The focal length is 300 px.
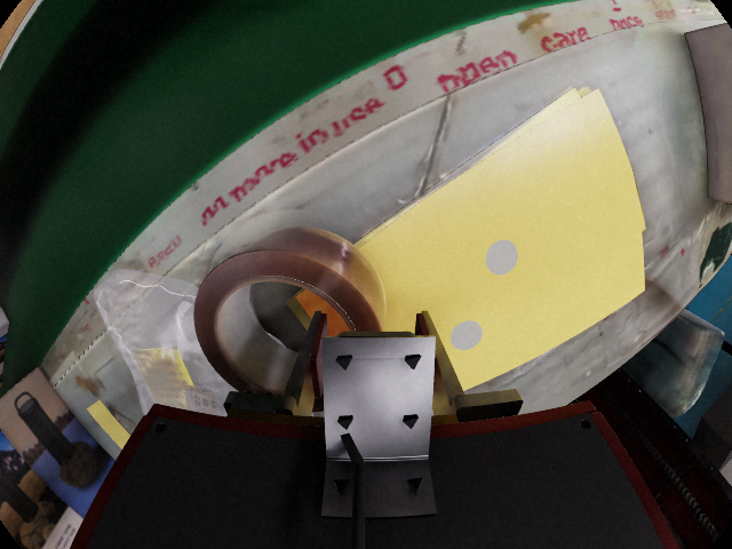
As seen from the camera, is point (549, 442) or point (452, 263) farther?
point (452, 263)

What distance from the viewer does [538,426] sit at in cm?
7.7

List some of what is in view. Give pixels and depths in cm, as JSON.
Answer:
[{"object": "round grey sticker", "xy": [468, 335], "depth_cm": 21.1}, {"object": "yellow strip", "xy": [120, 436], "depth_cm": 27.0}]

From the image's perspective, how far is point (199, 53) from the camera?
160 mm

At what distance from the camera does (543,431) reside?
0.07 meters

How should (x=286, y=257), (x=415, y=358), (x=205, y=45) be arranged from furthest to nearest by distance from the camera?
(x=205, y=45) > (x=286, y=257) > (x=415, y=358)

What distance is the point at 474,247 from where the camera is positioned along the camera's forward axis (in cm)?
19.2

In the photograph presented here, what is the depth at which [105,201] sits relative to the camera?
193 mm

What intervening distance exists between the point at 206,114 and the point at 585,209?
0.29m

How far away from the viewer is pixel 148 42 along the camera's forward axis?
0.498 feet

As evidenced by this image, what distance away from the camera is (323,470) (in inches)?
2.70

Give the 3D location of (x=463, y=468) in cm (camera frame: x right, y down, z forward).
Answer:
(2.6, 5.2, 6.8)

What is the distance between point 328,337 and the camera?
7.0 centimetres

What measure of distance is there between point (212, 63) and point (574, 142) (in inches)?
10.56

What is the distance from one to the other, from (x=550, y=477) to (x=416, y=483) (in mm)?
39

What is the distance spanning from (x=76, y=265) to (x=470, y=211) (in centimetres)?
36.8

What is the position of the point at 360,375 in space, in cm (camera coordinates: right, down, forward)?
(-0.1, 2.4, 7.0)

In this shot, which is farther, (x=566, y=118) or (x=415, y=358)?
(x=566, y=118)
